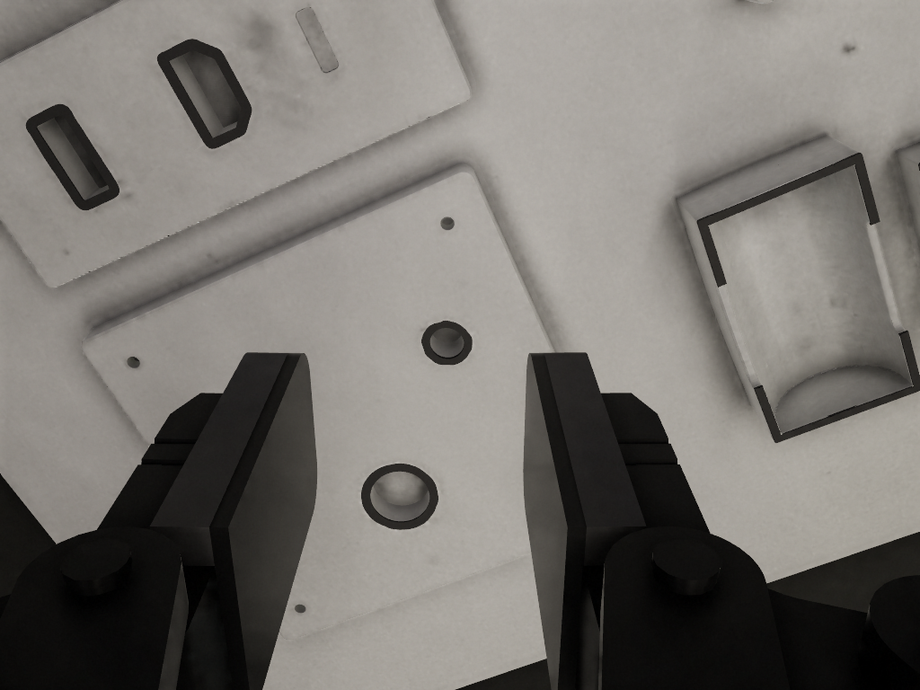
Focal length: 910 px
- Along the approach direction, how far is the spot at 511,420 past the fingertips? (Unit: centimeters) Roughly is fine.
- Approx. 12cm.
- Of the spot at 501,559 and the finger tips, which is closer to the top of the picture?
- The finger tips are nearer the top of the picture than the spot at 501,559.
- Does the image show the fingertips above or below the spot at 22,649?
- In the image, the fingertips are above the spot at 22,649.
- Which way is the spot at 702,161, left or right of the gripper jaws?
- The answer is right.
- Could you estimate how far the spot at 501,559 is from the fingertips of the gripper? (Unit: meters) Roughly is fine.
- 0.17m in a straight line.
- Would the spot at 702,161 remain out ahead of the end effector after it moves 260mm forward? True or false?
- false
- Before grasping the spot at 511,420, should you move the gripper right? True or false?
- true
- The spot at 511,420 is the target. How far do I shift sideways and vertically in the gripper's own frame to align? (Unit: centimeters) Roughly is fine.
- It's 2cm right and 7cm down in the gripper's frame.
